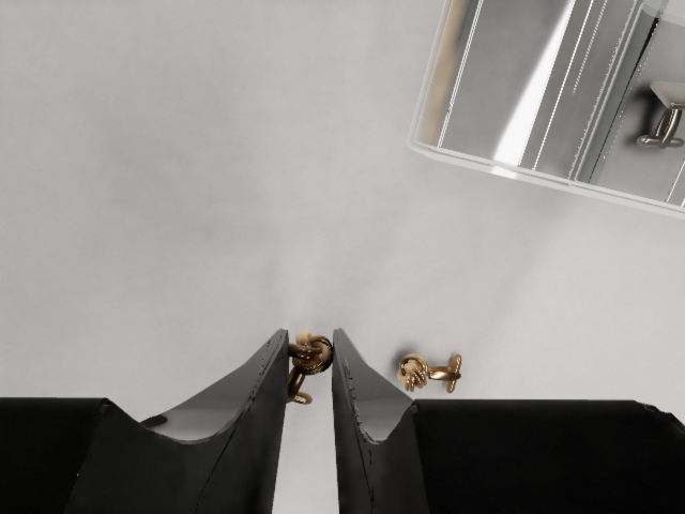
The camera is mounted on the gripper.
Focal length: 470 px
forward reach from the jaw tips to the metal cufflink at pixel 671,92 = 65 mm.
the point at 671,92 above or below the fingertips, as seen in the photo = Above.
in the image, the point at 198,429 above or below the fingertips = Below.
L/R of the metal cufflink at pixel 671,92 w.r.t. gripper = Right.
